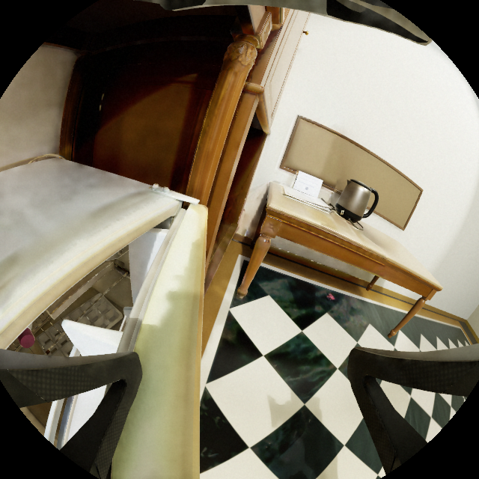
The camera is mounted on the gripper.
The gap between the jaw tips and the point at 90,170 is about 42.9 cm.
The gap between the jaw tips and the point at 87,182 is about 34.4 cm.
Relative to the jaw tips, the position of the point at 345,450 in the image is lower.
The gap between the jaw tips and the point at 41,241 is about 19.6 cm.
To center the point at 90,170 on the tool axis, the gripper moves 30.8 cm left and 19.7 cm up.
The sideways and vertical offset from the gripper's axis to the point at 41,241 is 18.3 cm left and 5.3 cm up.
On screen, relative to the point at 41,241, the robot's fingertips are lower.
